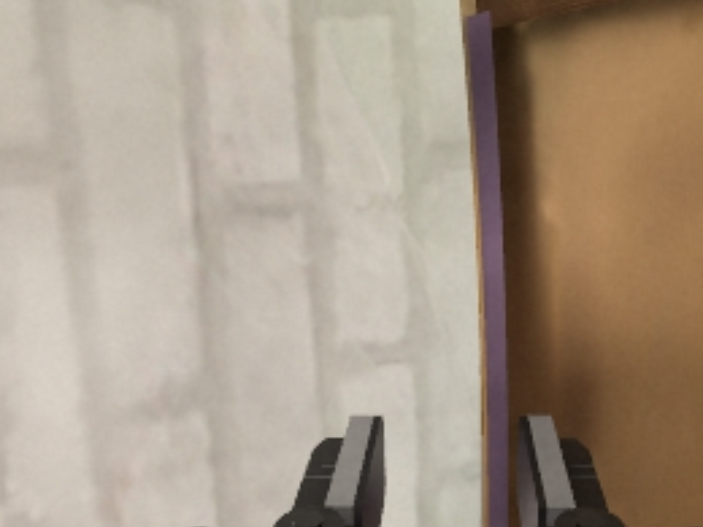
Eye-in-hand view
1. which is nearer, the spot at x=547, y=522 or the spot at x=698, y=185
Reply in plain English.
Looks like the spot at x=547, y=522.
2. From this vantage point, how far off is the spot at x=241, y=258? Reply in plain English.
427 mm or so.
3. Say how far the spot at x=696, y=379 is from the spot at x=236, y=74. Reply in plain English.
Approximately 281 mm.
